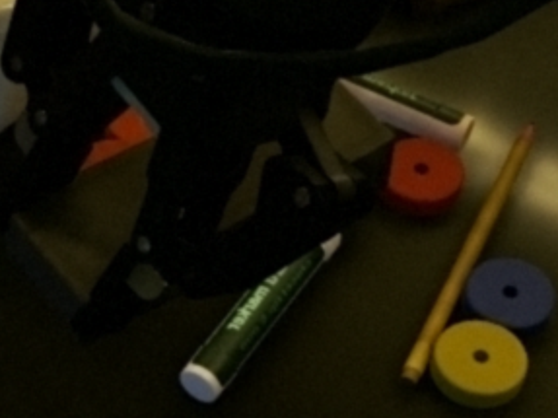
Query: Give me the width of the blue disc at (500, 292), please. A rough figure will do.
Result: 4 centimeters
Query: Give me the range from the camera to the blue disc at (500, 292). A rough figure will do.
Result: 72 centimeters
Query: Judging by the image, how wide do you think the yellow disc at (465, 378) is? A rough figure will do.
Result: 4 centimeters
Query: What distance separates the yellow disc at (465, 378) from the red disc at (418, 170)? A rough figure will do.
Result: 11 centimeters
